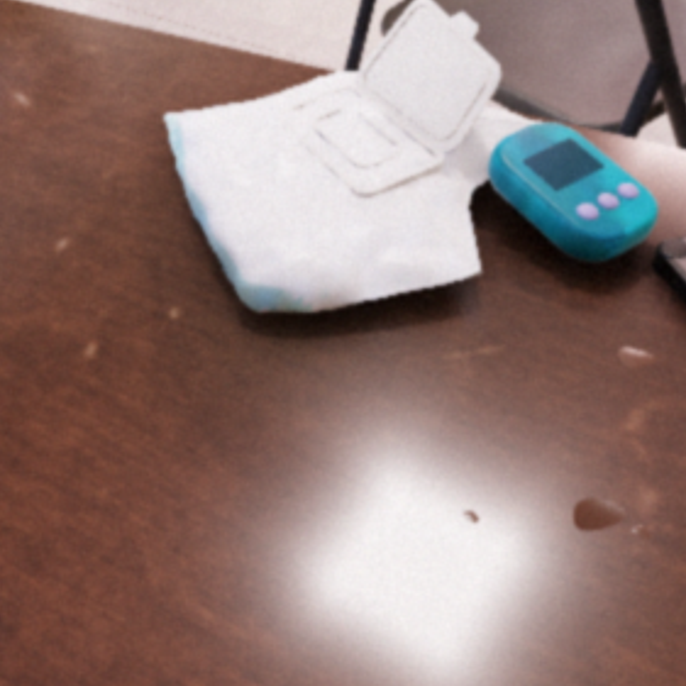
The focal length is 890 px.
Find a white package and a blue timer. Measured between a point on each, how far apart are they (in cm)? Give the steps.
White package: pixel (360, 230), depth ≈ 38.5 cm
Blue timer: pixel (609, 218), depth ≈ 37.3 cm
Difference across the image ≈ 10.3 cm
Depth difference = 38.5 - 37.3 = 1.2 cm
Straight-line distance = √(difference across the image² + depth difference²) = √(10.3² + 1.2²) = 10.4 cm
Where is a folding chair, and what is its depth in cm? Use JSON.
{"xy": [552, 40], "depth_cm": 106.1}
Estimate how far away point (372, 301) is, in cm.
39.1
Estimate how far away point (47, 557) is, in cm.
32.1
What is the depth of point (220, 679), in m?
0.282
